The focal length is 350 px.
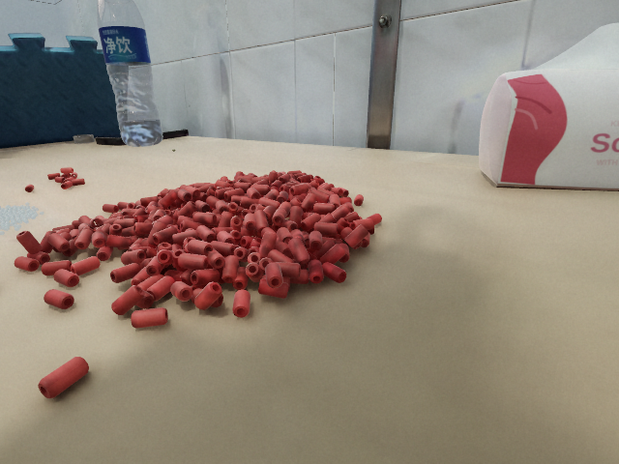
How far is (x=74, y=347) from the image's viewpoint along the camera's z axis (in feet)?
0.338

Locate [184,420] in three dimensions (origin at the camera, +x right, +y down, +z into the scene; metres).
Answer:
(-0.029, 0.043, 0.079)

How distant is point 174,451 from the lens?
0.072m

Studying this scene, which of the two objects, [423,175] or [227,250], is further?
[423,175]

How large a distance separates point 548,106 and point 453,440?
0.243 metres

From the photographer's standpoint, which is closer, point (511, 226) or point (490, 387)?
point (490, 387)

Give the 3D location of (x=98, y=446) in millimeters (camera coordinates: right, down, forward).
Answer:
(-46, 46, 73)

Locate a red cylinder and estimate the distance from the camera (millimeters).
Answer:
(50, 387), 83 millimeters

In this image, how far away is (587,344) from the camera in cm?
10.2

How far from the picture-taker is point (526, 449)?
0.073m

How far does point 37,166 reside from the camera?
0.414m

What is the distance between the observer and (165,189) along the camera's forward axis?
0.777ft

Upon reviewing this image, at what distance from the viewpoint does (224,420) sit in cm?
7.9

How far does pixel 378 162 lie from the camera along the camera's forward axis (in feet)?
1.207

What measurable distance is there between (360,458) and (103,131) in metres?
0.849

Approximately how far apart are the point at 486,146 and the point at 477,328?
0.206 m

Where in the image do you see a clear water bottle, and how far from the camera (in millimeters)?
(115, 21), 483 millimeters

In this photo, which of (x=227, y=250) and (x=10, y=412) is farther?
(x=227, y=250)

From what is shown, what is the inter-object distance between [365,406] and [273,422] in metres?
0.022
